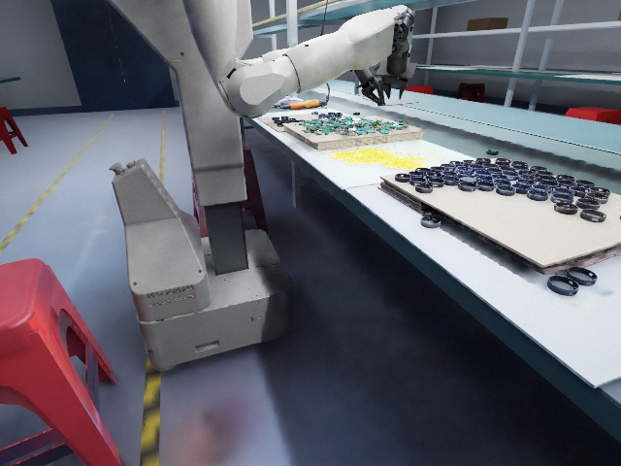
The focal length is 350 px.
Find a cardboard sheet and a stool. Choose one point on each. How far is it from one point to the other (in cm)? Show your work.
Cardboard sheet: at (338, 139), depth ≈ 96.2 cm
Stool: at (28, 315), depth ≈ 68.3 cm
Gap in the image plane ≈ 75.0 cm
Depth gap = 96.2 − 68.3 = 27.9 cm
Distance = √(gap in the image plane² + depth gap²) = √(75.0² + 27.9²) = 80.0 cm
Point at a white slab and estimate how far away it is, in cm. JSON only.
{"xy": [584, 330], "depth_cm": 34.5}
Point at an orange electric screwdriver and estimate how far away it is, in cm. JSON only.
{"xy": [315, 103], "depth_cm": 166.7}
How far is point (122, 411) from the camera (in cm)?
105.6
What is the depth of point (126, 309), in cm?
147.5
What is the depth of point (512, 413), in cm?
103.4
